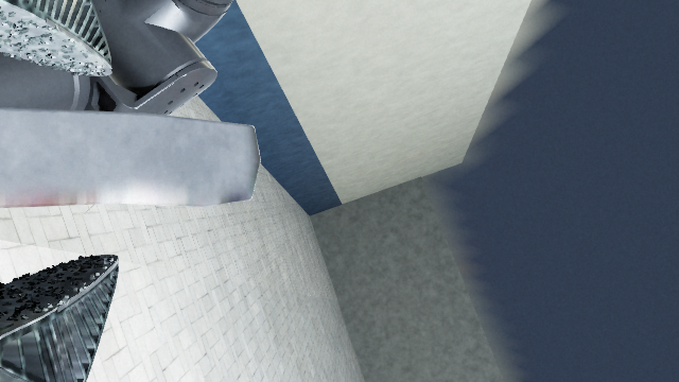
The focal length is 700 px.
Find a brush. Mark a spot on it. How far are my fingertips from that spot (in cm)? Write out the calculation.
Where the fingertips would meet: pixel (103, 165), depth ≈ 20.1 cm
Brush: pixel (126, 150), depth ≈ 19.4 cm
Ahead = object depth − fingertip depth = 19.4 − 20.1 = -0.7 cm
Right of the fingertips ≈ 0.9 cm
Down from the fingertips ≈ -0.4 cm
Distance = √(ahead² + right² + down²) = √((-0.7)² + 0.9² + (-0.4)²) = 1.2 cm
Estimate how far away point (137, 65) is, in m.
0.577
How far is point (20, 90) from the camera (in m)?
0.499
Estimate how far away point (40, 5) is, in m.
0.148
